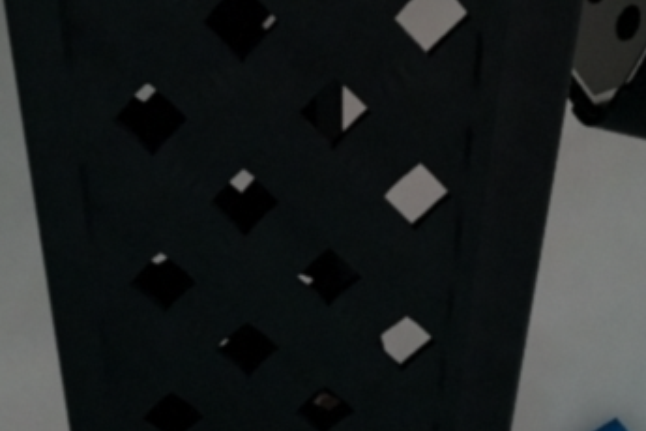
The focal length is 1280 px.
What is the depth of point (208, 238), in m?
0.16
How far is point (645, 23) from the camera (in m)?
0.29
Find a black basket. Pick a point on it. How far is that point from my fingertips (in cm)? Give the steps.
Where the fingertips would meet: at (315, 328), depth ≈ 13.3 cm
Black basket: at (173, 162), depth ≈ 14.8 cm
Ahead = object depth - fingertip depth = 14.8 - 13.3 = 1.5 cm
Right of the fingertips ≈ -1.6 cm
Down from the fingertips ≈ -1.9 cm
Distance = √(ahead² + right² + down²) = √(1.5² + (-1.6)² + (-1.9)²) = 2.9 cm
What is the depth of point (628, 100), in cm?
28.9
